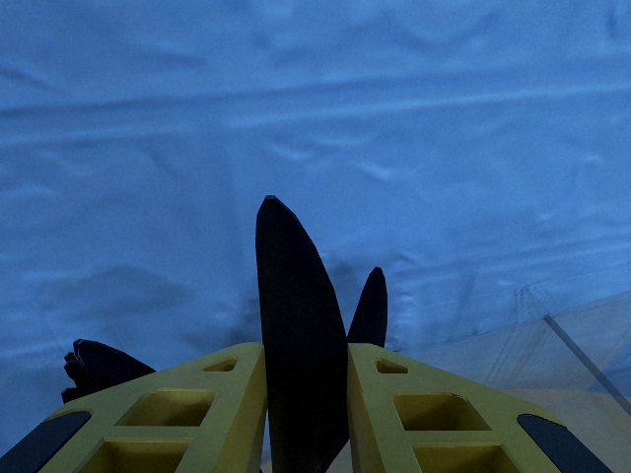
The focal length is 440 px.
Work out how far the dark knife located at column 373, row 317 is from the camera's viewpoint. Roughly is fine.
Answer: 15 centimetres.
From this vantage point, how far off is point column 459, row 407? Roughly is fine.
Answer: 7 centimetres.
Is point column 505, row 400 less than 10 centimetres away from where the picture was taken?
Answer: Yes.
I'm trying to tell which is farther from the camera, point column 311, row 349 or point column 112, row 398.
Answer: Point column 311, row 349.
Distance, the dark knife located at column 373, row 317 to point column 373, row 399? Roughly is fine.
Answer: 8 centimetres.
